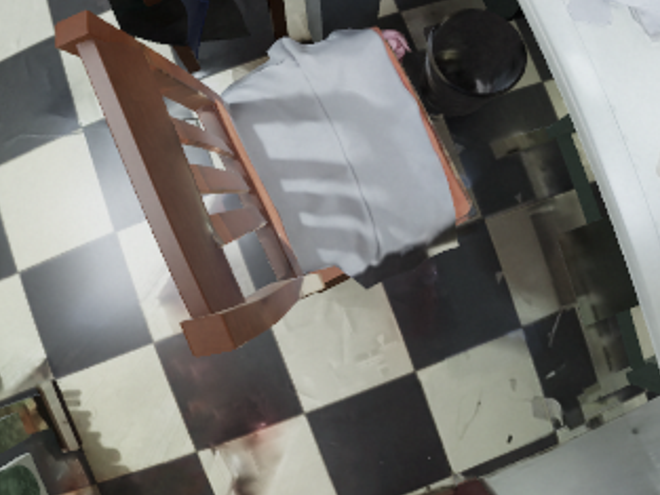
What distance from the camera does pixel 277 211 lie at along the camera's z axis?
111.8cm

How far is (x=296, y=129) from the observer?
1.131m

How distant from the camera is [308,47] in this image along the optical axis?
1.194 meters

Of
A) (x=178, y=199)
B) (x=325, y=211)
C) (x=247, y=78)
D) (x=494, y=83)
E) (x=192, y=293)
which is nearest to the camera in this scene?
(x=192, y=293)

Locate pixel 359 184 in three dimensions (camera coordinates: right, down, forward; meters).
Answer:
(0.053, -0.114, 1.115)

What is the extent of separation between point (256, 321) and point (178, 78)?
396 mm

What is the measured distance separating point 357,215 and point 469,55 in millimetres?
819

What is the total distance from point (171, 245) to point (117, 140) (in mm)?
126

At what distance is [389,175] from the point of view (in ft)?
3.742

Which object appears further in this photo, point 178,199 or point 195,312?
point 178,199

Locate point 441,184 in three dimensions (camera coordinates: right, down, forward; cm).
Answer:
(21.4, -12.2, 117.8)

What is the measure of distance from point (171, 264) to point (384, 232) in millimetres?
594

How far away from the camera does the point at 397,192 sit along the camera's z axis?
114.9cm

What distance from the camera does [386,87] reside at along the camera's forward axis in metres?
1.195

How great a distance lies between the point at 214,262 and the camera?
66.9 cm

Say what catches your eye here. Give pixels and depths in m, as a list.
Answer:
- black waste bin [481, 45]: 1.588 m
- wooden chair [157, 137]: 0.660 m

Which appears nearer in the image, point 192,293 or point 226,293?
point 192,293

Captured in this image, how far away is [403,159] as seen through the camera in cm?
115.5
